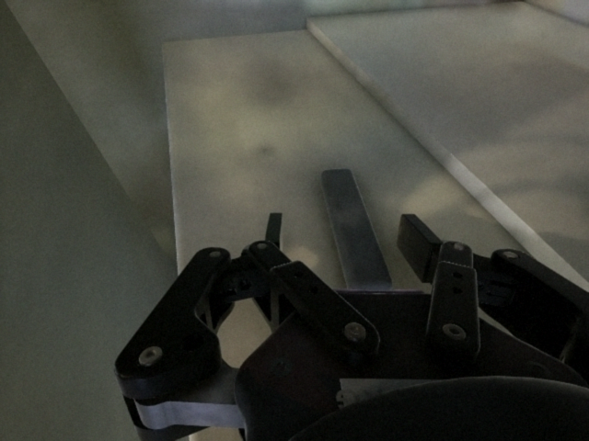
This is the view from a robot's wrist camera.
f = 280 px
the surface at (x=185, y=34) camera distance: 376 millimeters.
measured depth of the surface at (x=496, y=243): 184 millimeters.
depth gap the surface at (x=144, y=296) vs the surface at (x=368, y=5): 86 millimeters.
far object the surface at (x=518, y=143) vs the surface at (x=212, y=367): The surface at (x=518, y=143).
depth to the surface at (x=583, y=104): 272 millimeters.
